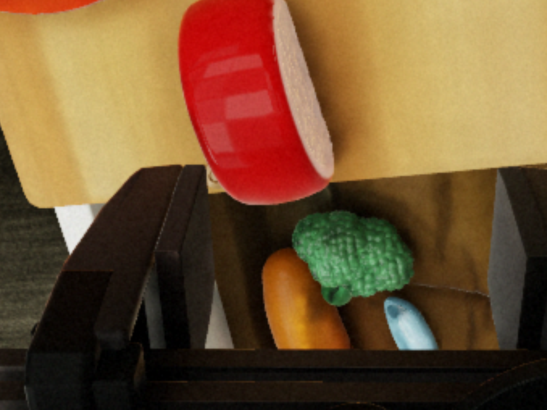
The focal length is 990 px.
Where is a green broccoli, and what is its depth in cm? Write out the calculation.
Location: (359, 246)
Endpoints: (308, 265), (401, 238)
Apparent span = sqrt((401 - 308)**2 + (265 - 238)**2) = 97 px
Actual span ~ 3.9 cm
Depth = focal length * actual span / apparent span = 990 * 3.9 / 97 = 39.8 cm
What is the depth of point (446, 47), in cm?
25.4
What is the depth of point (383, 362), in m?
0.13
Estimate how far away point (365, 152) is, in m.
0.27
